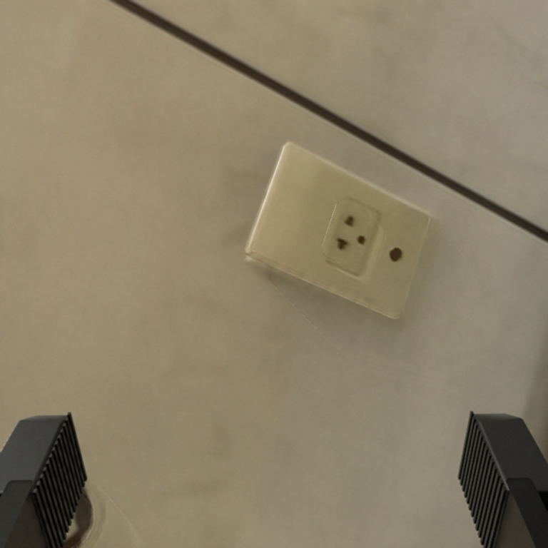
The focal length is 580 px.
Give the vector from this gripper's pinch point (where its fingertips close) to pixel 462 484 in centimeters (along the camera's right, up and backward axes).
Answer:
(3.6, -1.0, 0.0)

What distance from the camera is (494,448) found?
3.76 inches

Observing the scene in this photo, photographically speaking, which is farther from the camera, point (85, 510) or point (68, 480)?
point (85, 510)

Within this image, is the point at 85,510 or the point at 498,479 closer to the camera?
the point at 498,479

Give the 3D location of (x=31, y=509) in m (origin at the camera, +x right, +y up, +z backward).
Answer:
(-0.037, -0.036, -0.088)

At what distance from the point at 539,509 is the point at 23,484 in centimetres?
7.7

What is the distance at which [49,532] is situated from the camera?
0.093m

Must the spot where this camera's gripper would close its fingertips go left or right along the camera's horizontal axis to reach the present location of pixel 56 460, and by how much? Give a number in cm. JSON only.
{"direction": "left", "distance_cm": 3.6}

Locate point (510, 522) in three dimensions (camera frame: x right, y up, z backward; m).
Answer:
(0.036, -0.038, -0.088)

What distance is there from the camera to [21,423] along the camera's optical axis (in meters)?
0.100

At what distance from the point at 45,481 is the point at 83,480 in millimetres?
19

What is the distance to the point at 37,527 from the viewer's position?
0.090 metres

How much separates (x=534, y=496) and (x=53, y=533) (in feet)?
0.249

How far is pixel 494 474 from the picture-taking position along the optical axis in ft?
0.305

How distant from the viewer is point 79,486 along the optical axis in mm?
107

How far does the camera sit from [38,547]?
0.091 metres

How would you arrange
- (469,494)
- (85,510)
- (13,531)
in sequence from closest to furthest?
(13,531)
(469,494)
(85,510)

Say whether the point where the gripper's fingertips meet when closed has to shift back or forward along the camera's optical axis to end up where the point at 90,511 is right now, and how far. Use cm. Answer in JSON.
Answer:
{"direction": "forward", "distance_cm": 20.0}

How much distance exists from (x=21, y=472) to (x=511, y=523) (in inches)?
2.98

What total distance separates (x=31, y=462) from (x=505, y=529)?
7.5 centimetres

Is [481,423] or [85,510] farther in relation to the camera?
[85,510]

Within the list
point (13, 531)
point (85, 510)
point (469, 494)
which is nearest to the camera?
point (13, 531)

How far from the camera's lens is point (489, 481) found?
0.315 feet

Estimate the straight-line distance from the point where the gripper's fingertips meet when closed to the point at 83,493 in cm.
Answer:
24.1

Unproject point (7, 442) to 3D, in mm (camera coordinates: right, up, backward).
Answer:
(-44, -28, -96)

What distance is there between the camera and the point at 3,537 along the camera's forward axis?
0.264ft
